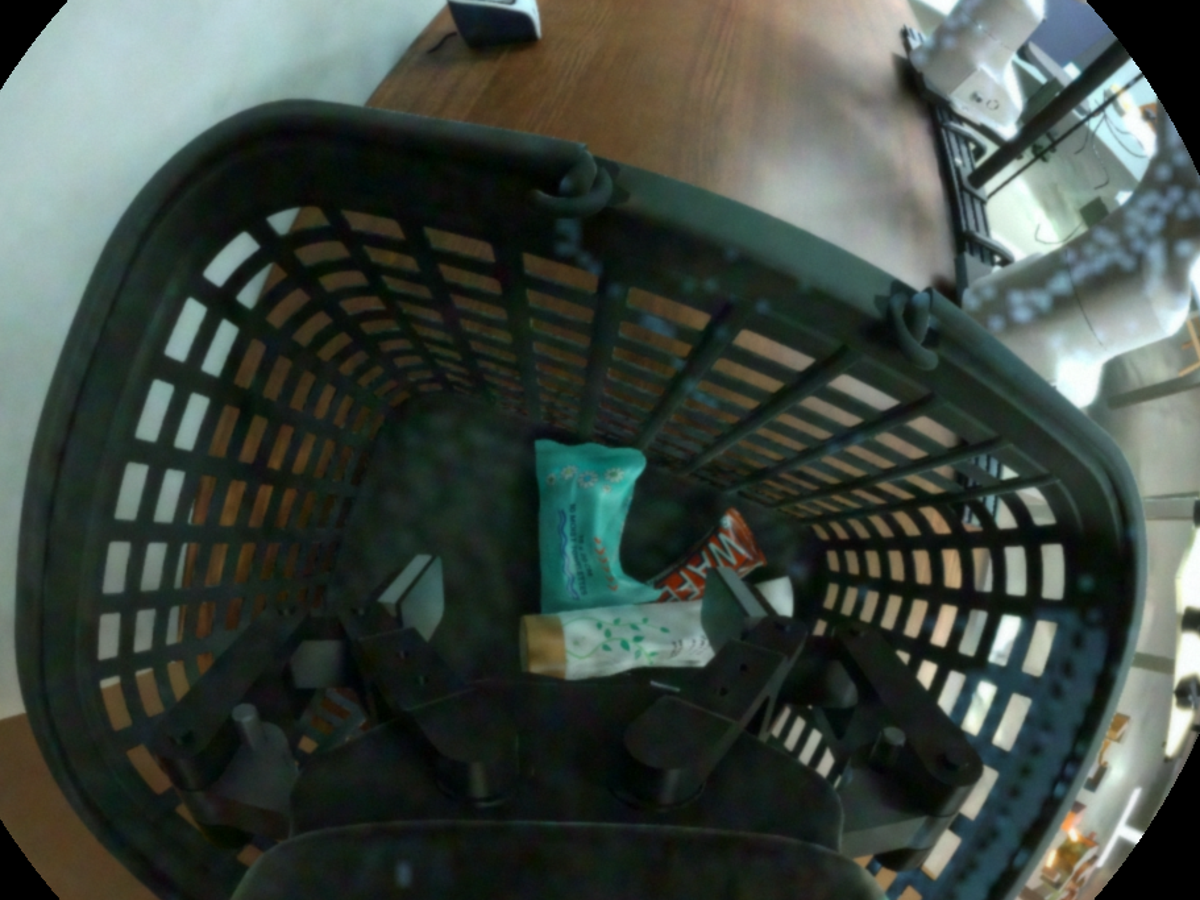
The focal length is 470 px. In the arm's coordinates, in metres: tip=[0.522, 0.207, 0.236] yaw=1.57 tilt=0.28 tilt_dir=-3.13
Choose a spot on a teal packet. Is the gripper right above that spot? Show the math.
Teal packet: at (582, 533)
Spot straight below the gripper: (574, 549)
Gap right in the picture ~ 0.005 m
Gap up in the picture ~ 0.010 m
Picture right, in the arm's axes = (cos(yaw), sin(yaw)) = (cos(1.57), sin(1.57)) = (0.001, 1.000)
Picture up, in the arm's axes = (-sin(yaw), cos(yaw)) = (-1.000, 0.001)
Move = gap right * picture right + gap up * picture up = 0.005 * (0.001, 1.000) + 0.010 * (-1.000, 0.001) = (-0.010, 0.005) m
Goal = tip + move = (0.522, 0.207) + (-0.010, 0.005) = (0.512, 0.212) m
Length of the move = sqrt((-0.010)**2 + 0.005**2) = 0.011 m
Lined up (within 0.02 m)? 0.011 < 0.02, so yes
